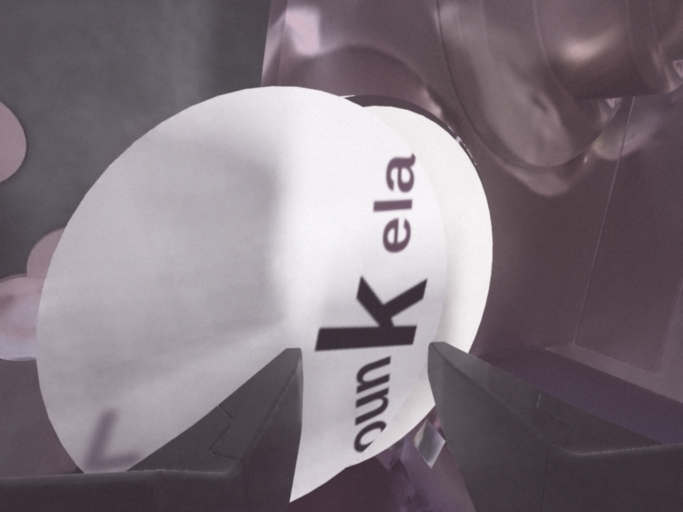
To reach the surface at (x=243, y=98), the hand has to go left.
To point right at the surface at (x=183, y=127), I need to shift 0.04 m left and 0.06 m up.
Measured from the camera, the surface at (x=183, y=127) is 0.10 m away.
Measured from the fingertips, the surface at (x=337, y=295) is 0.03 m away.
